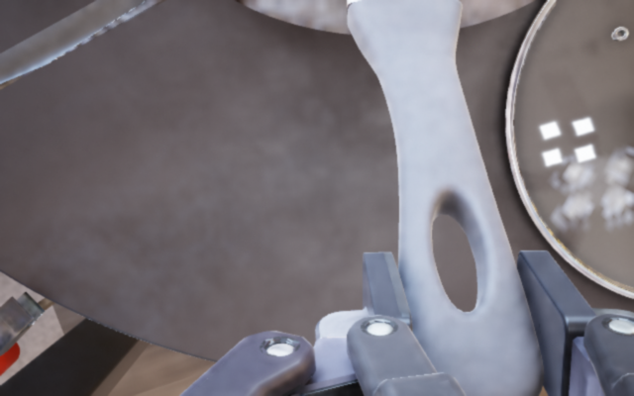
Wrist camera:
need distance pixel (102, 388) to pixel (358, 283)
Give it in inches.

18 inches

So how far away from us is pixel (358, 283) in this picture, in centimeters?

49 centimeters

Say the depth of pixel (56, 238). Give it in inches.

19 inches

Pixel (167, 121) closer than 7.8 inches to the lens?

no

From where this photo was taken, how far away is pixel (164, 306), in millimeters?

492 millimeters

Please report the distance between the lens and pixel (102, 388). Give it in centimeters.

79 centimeters

